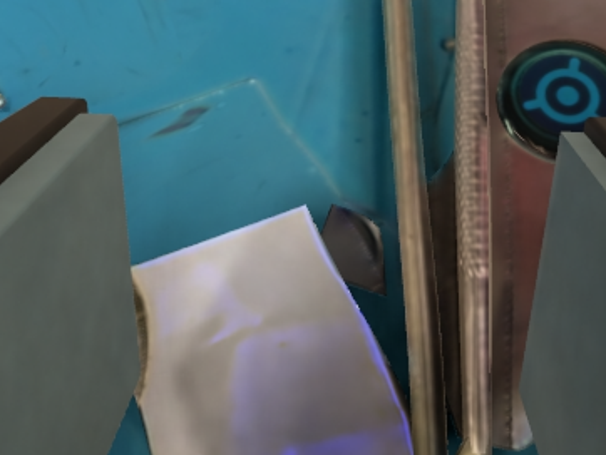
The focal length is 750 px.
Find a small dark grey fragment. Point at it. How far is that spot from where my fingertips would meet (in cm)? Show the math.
Where the fingertips would meet: at (330, 262), depth ≈ 7.2 cm
Small dark grey fragment: at (365, 271), depth ≈ 9.7 cm
Ahead = object depth - fingertip depth = 9.7 - 7.2 = 2.5 cm
Right of the fingertips ≈ 0.4 cm
Down from the fingertips ≈ 0.3 cm
Distance = √(ahead² + right² + down²) = √(2.5² + 0.4² + 0.3²) = 2.5 cm
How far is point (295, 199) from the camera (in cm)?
10.3
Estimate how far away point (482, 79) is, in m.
0.101
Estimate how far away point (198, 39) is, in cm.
11.2
